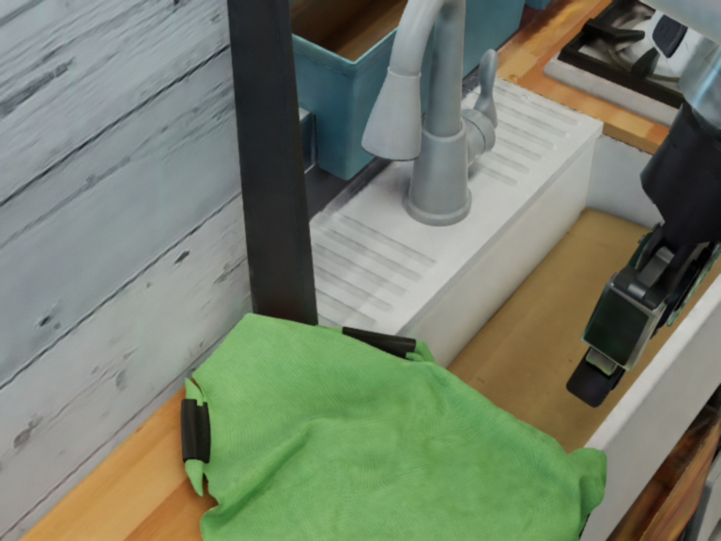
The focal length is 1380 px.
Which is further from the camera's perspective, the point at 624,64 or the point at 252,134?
the point at 624,64

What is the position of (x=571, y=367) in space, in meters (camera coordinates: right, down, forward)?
(0.158, 0.073, 1.031)

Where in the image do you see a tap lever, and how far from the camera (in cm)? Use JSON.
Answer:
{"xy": [486, 105], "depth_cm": 100.9}

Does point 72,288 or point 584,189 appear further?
point 584,189

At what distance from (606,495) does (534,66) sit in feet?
1.26

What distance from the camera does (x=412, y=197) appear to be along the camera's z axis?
3.328 ft

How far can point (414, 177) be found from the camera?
100.3 centimetres

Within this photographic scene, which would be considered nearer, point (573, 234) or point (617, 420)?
point (617, 420)

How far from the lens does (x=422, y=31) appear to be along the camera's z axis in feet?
2.75

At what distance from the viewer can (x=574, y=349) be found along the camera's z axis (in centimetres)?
104.5

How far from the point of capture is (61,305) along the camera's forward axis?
763mm

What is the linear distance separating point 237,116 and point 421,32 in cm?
12.4

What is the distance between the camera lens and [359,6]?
1.01 m

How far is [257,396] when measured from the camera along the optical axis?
891mm

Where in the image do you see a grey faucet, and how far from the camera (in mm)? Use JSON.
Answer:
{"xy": [400, 108], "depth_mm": 851}

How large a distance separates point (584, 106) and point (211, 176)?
1.313 ft

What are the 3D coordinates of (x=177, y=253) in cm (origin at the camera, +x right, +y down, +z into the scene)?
(-11.1, -1.1, 83.4)

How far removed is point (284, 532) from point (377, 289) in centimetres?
21.6

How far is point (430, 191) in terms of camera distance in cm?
99.6
